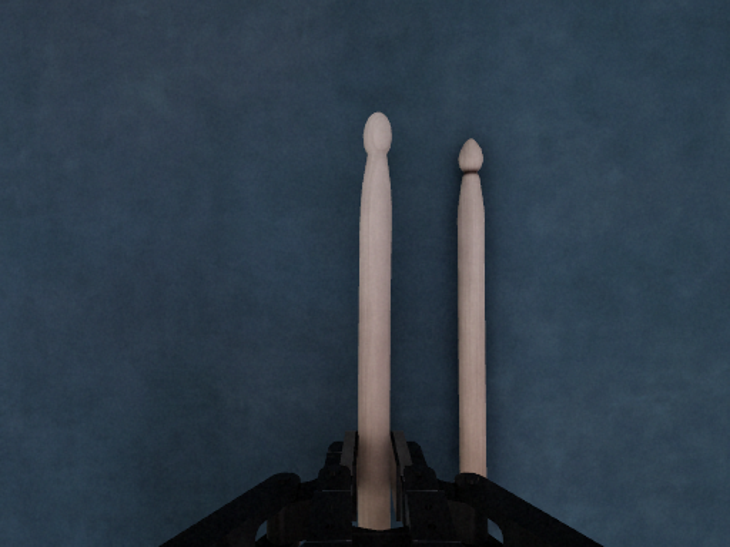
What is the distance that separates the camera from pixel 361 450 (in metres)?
0.18

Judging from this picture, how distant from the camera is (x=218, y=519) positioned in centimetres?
12.0

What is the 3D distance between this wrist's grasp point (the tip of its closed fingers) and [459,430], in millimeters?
66

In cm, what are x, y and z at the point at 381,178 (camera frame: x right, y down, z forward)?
(0.7, -4.3, 17.8)

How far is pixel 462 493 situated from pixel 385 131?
14.8 centimetres

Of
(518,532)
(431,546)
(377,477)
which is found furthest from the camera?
(377,477)

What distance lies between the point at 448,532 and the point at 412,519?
0.034 feet

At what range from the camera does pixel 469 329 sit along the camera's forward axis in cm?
22.0

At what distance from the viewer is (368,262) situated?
7.02 inches

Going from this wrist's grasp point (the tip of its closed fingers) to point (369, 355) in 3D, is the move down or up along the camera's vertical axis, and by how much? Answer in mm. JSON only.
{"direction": "up", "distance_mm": 49}

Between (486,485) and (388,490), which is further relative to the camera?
(388,490)

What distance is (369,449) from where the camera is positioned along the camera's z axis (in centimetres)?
17.8

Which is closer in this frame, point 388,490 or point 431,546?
point 431,546

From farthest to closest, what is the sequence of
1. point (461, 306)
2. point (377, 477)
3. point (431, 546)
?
point (461, 306) → point (377, 477) → point (431, 546)

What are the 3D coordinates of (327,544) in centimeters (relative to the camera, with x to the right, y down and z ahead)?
(-0.9, 6.7, 9.8)

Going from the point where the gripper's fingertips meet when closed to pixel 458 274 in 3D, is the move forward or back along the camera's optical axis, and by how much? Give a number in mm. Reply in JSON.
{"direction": "forward", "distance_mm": 42}

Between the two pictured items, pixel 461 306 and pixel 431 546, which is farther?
pixel 461 306

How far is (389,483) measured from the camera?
18.4cm

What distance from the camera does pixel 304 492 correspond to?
0.14 metres

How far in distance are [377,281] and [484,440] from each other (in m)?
0.12

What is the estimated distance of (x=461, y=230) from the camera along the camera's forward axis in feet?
0.73

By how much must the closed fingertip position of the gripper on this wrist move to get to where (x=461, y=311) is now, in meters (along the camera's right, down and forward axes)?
(0.050, -0.065, 0.039)

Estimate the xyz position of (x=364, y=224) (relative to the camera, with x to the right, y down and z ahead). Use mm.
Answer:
(0, -22, 180)

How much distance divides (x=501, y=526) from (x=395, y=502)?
4.7 centimetres

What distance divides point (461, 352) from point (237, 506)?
14.0 cm

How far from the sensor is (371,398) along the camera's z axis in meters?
0.18

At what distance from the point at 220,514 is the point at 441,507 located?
0.07m
